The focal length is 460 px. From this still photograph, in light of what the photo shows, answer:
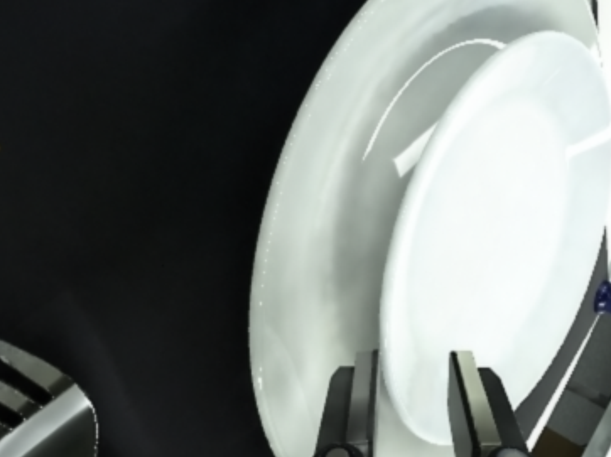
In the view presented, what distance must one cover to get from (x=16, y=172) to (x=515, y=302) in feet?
0.728

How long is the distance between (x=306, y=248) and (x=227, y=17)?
6.8 cm

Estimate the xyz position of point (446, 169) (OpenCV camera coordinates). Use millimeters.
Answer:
(57, -24, 173)

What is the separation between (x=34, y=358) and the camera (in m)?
0.117

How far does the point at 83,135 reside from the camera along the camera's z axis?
0.117 m

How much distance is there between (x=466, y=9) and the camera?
6.07 inches

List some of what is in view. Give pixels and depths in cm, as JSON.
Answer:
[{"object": "small white plate", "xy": [519, 220], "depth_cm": 21.8}]

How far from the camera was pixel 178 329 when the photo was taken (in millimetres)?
146

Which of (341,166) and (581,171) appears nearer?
(341,166)

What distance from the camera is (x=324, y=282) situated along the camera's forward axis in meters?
0.156

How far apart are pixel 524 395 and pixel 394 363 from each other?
4.87 inches

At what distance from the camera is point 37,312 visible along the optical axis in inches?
4.85

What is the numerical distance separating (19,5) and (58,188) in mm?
39

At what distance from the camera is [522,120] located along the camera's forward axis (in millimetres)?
198

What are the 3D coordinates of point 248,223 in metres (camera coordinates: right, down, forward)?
(-0.015, -0.003, 0.149)

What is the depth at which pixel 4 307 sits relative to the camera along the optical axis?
0.119 m
